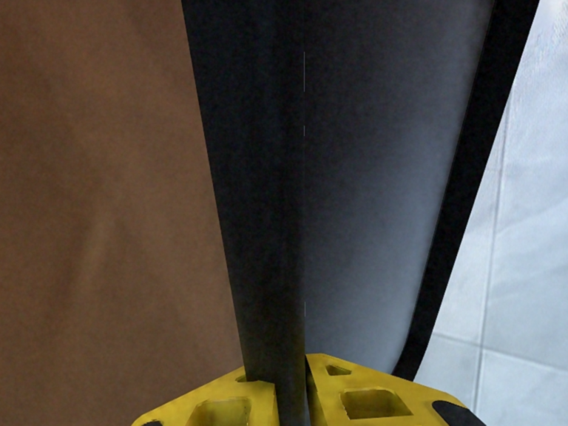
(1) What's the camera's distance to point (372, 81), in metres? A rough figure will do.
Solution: ~0.10 metres.
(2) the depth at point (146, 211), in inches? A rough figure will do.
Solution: ~5 inches.
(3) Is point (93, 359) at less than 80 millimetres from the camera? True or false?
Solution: False.
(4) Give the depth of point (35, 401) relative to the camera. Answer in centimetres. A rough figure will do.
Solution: ~9 centimetres.
